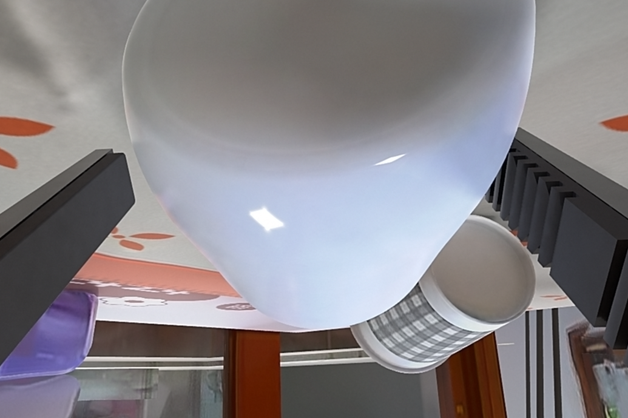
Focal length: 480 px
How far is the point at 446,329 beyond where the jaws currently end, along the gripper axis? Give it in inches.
~3.5 in
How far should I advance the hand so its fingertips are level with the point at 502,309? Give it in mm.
~90 mm
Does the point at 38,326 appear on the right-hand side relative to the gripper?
no
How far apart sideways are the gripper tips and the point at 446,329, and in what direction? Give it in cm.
right: 6.7 cm
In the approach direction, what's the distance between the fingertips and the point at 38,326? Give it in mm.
~207 mm
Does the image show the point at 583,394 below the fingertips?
yes
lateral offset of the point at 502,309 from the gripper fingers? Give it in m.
right: 0.092 m
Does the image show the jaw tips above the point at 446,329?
yes
